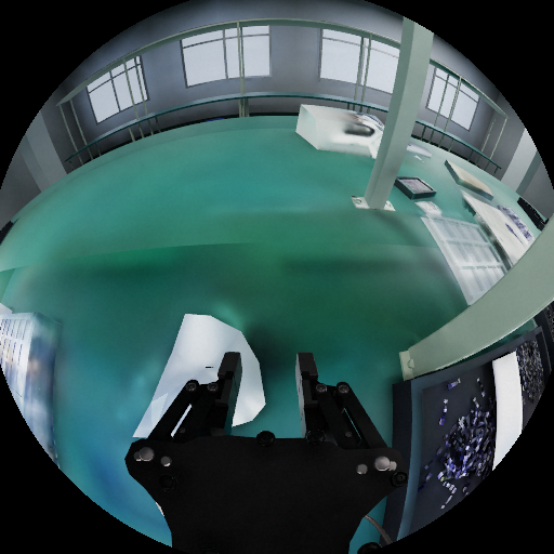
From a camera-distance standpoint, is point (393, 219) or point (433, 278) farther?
point (393, 219)

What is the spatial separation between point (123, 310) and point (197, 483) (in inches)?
10.98

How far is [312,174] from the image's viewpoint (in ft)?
1.36

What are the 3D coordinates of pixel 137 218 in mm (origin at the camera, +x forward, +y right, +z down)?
(344, -298, -126)

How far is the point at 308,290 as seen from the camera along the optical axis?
0.25 meters

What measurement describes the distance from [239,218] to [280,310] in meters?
0.18

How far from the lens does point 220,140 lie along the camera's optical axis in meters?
0.59

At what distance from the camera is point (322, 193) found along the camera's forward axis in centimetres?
37.1

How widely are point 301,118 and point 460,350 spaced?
0.77 meters

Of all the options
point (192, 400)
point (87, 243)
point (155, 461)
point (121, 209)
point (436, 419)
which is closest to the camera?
point (155, 461)

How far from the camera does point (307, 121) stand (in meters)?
0.51

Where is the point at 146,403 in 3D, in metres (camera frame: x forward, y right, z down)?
(0.162, -0.149, 0.144)

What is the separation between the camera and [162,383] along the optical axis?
0.17 m

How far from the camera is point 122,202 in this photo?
0.39 meters

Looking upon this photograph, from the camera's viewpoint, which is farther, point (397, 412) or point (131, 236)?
point (131, 236)

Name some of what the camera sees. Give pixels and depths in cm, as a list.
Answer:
- large white sheet (491,215): 36.8 cm
- grey metal post (476,335): 9.9 cm
- large white block (356,139): 46.7 cm

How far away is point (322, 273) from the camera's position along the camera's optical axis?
26.2 cm

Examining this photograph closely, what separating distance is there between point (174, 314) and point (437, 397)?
33.5cm
